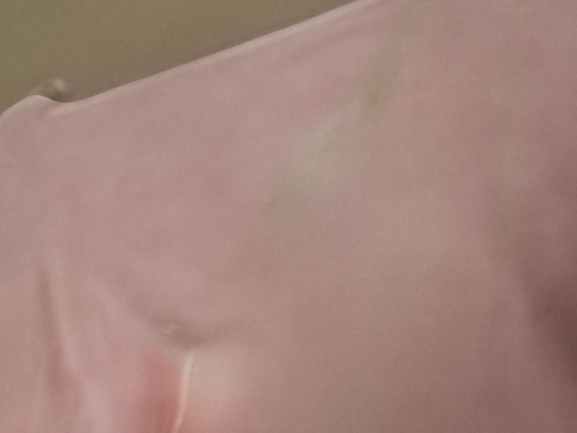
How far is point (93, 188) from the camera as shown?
0.453 m

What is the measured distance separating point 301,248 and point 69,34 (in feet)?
0.756

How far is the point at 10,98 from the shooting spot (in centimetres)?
51.5

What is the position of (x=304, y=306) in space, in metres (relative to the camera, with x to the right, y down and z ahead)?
(0.007, 0.038, 0.379)

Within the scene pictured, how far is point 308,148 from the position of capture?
42.8cm

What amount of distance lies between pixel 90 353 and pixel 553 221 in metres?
0.206

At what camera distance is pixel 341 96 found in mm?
441

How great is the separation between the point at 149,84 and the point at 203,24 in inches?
1.96

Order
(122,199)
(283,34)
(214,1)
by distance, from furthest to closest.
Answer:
(214,1) → (283,34) → (122,199)

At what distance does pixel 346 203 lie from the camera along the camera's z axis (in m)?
0.403

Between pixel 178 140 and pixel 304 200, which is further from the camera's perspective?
pixel 178 140

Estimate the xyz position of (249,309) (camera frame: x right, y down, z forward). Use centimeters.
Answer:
(-1.7, 4.0, 38.5)

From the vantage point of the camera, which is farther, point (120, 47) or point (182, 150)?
point (120, 47)

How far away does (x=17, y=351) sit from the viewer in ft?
1.339

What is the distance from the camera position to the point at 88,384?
38.3 cm

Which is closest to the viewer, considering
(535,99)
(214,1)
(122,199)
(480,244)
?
(480,244)

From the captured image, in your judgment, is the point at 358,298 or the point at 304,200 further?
the point at 304,200

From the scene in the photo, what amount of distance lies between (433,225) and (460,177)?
0.027 meters

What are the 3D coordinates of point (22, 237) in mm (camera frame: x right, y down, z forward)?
(-136, 11, 448)

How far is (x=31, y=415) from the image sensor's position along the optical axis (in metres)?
0.386

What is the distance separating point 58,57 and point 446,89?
23.6cm

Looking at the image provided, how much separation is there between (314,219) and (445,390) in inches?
4.01

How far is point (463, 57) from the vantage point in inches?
17.04
